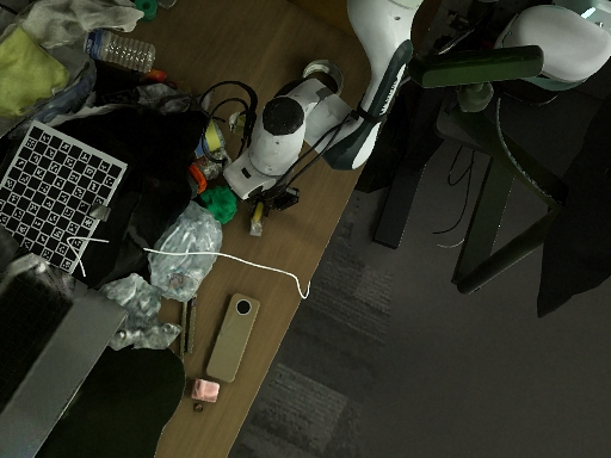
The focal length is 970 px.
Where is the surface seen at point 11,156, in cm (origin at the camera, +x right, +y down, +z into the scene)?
(-55.1, -13.5, 181.7)

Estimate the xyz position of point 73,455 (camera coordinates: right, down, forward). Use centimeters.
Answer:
(-40.3, 39.2, 168.4)

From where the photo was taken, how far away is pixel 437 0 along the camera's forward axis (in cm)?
210.1

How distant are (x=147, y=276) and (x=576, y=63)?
0.875m

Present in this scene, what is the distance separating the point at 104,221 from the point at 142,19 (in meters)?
0.493

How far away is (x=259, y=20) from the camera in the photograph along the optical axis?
2031 millimetres

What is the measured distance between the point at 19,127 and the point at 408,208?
48.41 inches

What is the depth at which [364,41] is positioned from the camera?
5.102 feet

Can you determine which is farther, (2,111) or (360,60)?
(360,60)

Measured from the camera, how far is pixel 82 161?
69.08 inches

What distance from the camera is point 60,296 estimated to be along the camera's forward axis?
67.10 inches

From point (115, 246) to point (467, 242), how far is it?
24.95 inches

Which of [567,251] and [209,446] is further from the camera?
[209,446]

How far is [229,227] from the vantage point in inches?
75.15

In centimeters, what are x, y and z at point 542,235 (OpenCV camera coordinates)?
(33.4, 0.9, 136.9)

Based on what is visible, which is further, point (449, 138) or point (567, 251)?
point (449, 138)

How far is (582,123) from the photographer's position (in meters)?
1.842

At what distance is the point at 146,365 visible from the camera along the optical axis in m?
1.755

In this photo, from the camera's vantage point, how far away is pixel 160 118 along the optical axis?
185.5cm

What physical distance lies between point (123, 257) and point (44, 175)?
214 millimetres

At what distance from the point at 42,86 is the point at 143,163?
11.05 inches

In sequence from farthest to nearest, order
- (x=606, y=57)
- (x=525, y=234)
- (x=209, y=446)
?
(x=209, y=446), (x=606, y=57), (x=525, y=234)

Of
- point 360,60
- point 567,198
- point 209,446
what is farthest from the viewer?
point 360,60
